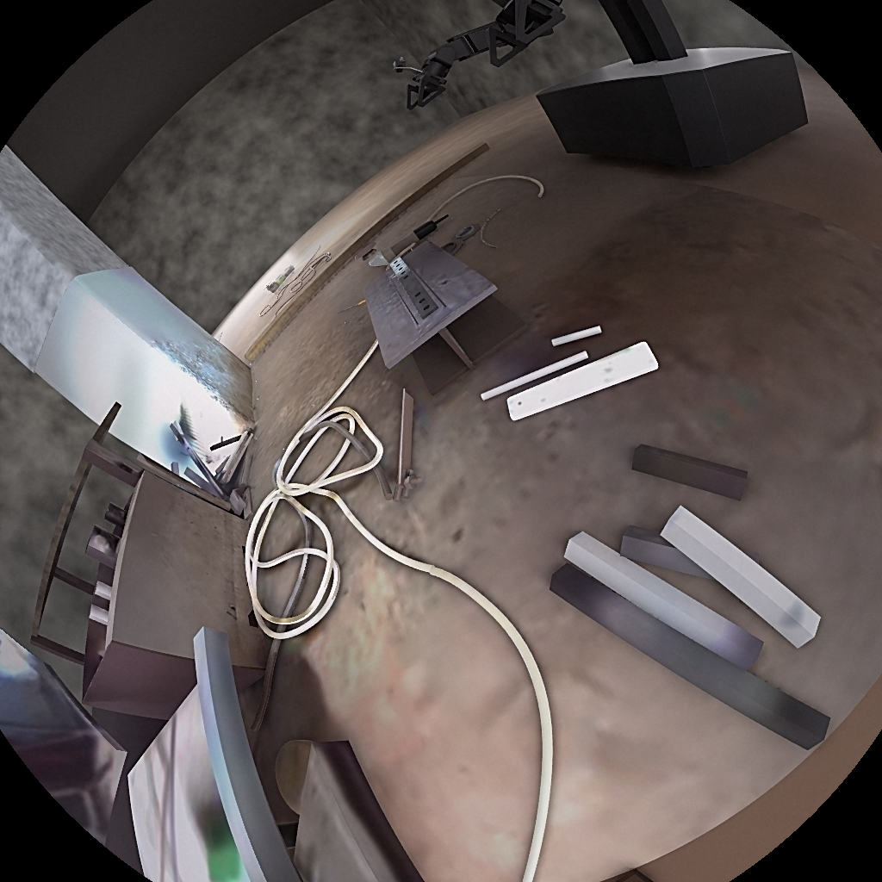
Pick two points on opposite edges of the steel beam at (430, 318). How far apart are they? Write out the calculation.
True size ≈ 19.7 cm
Edges: (382, 357), (484, 277)
Size in pixels = √((484 - 382)² + (357 - 277)²) = 130 px
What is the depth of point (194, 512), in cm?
61.7
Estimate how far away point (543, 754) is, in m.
0.23
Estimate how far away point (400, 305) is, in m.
0.61
